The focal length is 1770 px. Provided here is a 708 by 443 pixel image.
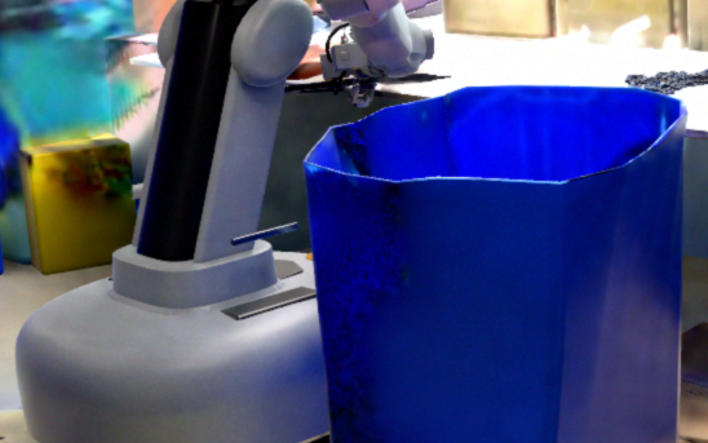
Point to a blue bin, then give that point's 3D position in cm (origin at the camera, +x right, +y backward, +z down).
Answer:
[467, 202], at (14.8, -231.5, -2.5)

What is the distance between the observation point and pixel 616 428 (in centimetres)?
258.6

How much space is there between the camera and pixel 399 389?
2464mm

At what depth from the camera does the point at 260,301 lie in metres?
2.88

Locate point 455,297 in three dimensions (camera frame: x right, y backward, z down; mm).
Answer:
(136, -2370, 102)

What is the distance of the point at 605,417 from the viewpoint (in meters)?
2.54

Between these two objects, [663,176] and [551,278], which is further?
[663,176]

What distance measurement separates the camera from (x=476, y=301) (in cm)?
236.4

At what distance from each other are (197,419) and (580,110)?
0.77m

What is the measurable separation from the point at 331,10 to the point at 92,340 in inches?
26.08

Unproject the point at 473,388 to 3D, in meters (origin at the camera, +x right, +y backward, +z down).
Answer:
(0.164, -2.422, 0.228)

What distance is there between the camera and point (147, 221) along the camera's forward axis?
294.5 centimetres

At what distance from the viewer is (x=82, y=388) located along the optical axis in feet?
9.05

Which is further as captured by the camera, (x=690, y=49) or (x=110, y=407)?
(x=690, y=49)

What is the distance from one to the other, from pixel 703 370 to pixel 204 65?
3.485ft

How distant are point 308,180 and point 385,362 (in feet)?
0.90

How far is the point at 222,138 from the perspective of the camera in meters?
2.86

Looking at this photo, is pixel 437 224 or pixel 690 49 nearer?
pixel 437 224
